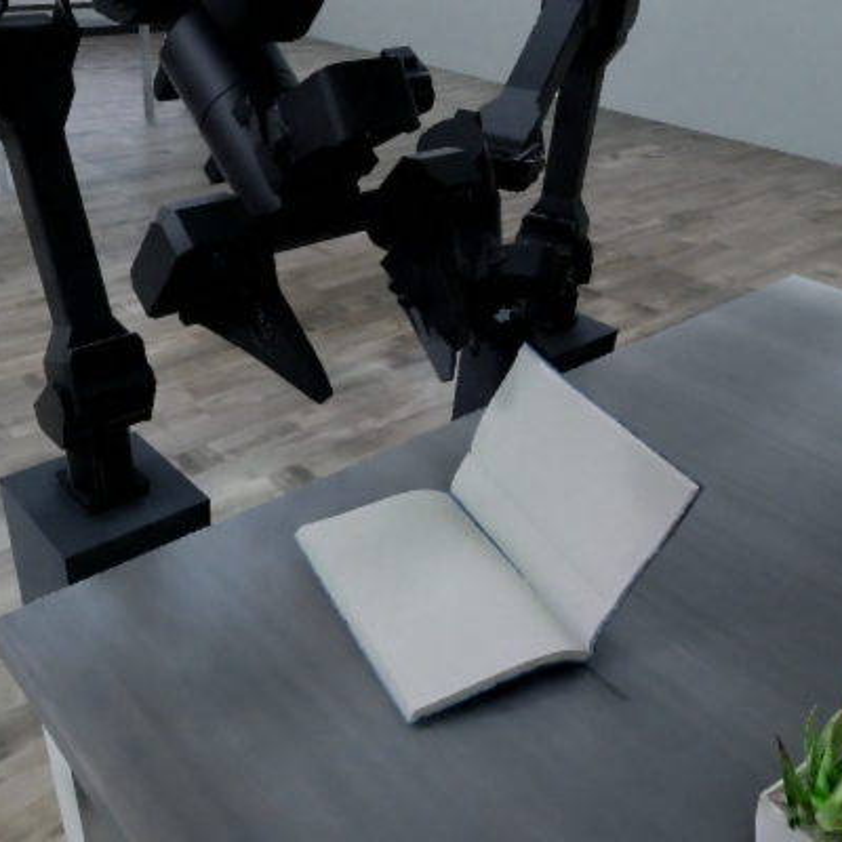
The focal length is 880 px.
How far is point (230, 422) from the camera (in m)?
2.35
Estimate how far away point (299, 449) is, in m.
2.25
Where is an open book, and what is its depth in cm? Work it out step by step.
Pixel: (508, 590)
Opposite edges: (381, 682), (661, 452)
Span in the image = sqrt((661 - 381)^2 + (682 - 452)^2) = 362 px
Actual span ≈ 25.1 cm
Depth = focal length * actual span / span in the image = 880 * 25.1 / 362 = 61.0 cm
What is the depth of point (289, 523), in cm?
76.7
